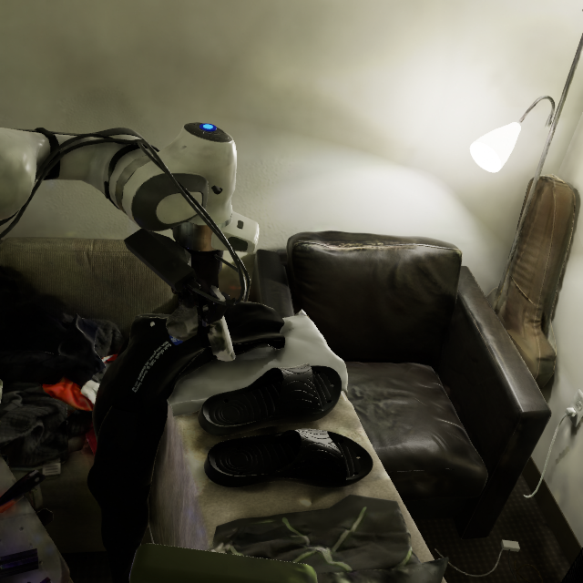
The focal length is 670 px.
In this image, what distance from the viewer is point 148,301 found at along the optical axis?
2.168 metres

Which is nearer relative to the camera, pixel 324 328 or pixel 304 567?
pixel 304 567

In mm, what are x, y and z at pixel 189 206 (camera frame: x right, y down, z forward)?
(-140, -116, 917)

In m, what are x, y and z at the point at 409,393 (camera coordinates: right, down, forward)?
(0.405, 0.349, 2.309)

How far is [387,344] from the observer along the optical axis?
2.411 metres

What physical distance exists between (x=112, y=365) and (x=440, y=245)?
1298mm

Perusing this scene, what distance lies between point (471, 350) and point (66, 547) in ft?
4.731

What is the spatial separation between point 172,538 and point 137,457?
7.17 inches

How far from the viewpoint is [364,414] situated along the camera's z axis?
86.40 inches

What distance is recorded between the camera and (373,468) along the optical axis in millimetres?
1234

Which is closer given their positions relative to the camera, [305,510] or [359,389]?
[305,510]

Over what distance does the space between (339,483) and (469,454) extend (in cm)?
108.5

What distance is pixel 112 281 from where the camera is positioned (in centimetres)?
212.5

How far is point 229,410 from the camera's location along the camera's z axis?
50.10 inches

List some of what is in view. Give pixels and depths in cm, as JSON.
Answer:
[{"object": "black slipper", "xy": [273, 391], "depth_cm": 132.6}, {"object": "orange cloth", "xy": [79, 401], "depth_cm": 188.1}, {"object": "floor lamp", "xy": [540, 167], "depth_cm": 225.8}]

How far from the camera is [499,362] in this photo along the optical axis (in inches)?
84.38

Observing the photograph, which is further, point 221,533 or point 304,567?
point 221,533

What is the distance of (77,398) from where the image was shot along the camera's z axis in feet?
6.168
